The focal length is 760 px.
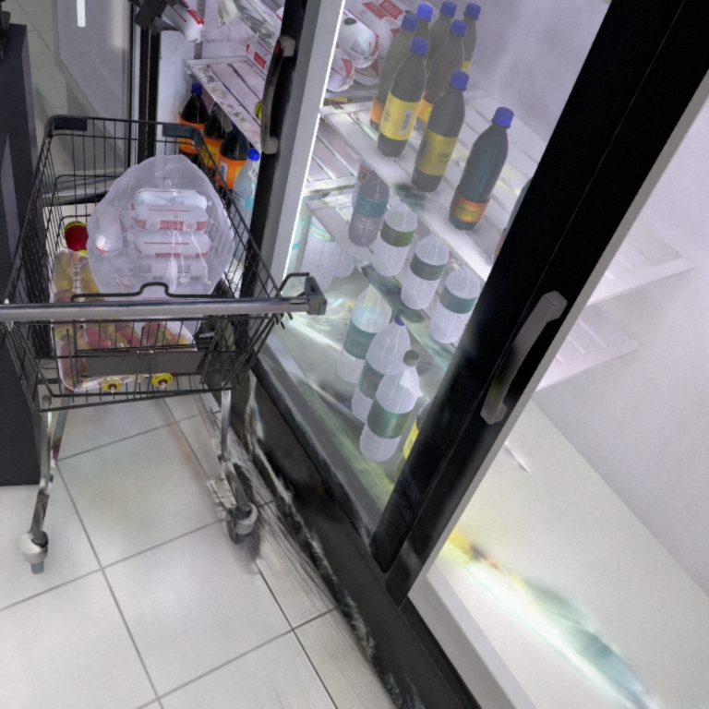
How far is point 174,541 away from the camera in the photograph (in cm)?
196.9

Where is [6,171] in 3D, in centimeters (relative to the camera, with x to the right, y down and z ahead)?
(-64.7, -34.1, 140.7)

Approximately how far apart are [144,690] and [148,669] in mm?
48

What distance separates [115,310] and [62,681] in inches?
37.47

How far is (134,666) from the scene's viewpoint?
1732mm

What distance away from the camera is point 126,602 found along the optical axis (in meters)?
1.831

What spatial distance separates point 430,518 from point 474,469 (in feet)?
0.622

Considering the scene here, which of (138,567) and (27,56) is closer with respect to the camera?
(27,56)

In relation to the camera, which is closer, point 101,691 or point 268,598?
point 101,691

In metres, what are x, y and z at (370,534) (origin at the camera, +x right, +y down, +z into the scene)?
(0.034, 0.377, 1.578)

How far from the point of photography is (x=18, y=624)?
174.1 cm

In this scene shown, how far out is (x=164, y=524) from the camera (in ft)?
6.547

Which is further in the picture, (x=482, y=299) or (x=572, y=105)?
(x=482, y=299)

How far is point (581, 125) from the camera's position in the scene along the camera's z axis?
893 mm

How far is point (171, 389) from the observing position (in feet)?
7.597

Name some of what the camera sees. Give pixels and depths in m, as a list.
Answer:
- translucent plastic bag [130, 251]: 1.734 m
- black wire shopping cart [241, 520]: 1.857 m

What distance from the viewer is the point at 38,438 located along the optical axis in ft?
6.338

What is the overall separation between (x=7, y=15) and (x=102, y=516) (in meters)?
1.226
